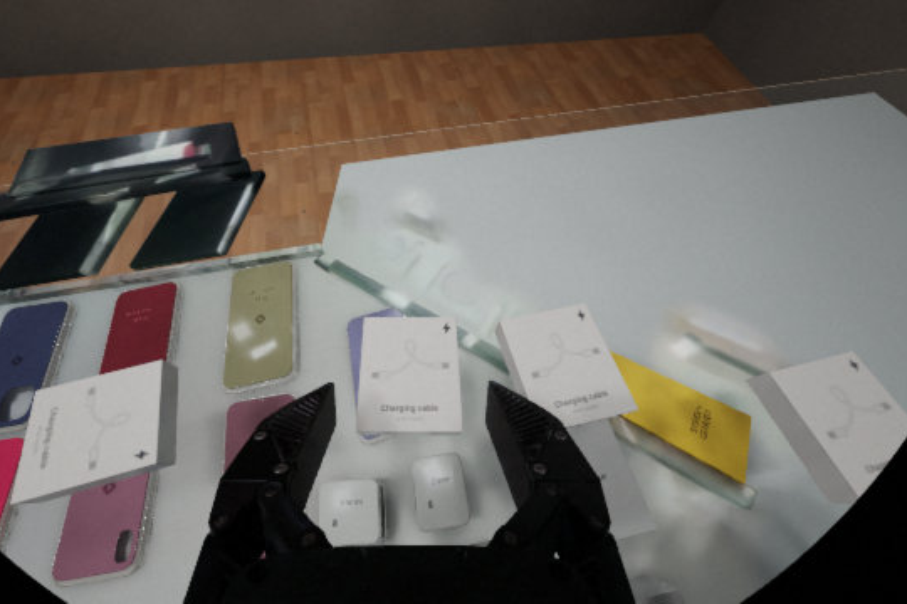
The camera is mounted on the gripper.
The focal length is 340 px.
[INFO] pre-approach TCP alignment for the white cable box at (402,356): Left 0.6 cm, up 0.8 cm
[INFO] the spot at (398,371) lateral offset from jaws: Left 0.8 cm
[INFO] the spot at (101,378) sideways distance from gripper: Left 20.8 cm
